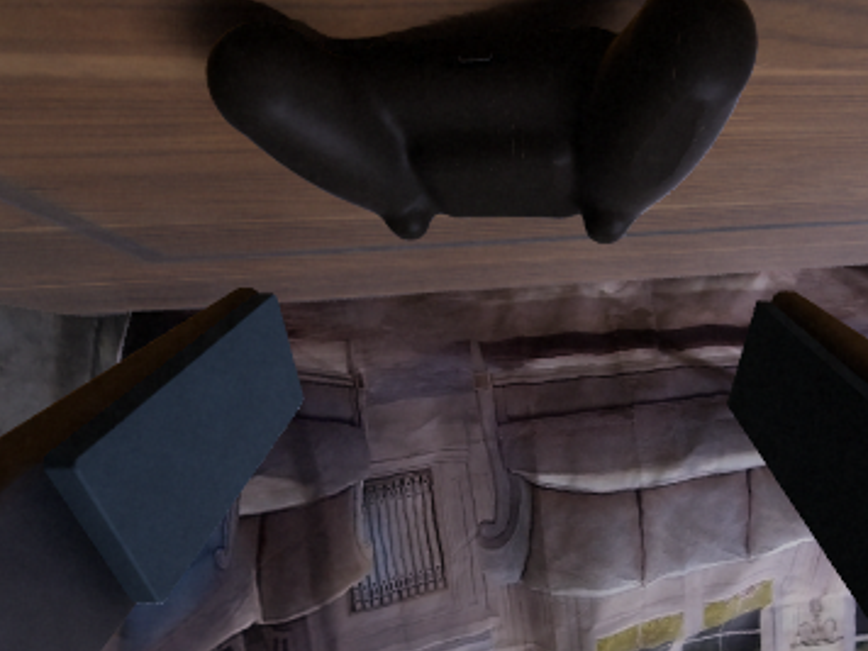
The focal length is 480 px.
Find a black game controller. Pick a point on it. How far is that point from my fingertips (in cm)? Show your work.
Where the fingertips would meet: pixel (512, 350), depth ≈ 8.4 cm
Black game controller: pixel (583, 137), depth ≈ 16.2 cm
Ahead = object depth − fingertip depth = 16.2 − 8.4 = 7.8 cm
Right of the fingertips ≈ 2.6 cm
Down from the fingertips ≈ -7.8 cm
Straight-line distance = √(ahead² + right² + down²) = √(7.8² + 2.6² + (-7.8)²) = 11.3 cm
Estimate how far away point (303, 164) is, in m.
0.169
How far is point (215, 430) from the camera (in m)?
0.064
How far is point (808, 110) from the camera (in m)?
0.249
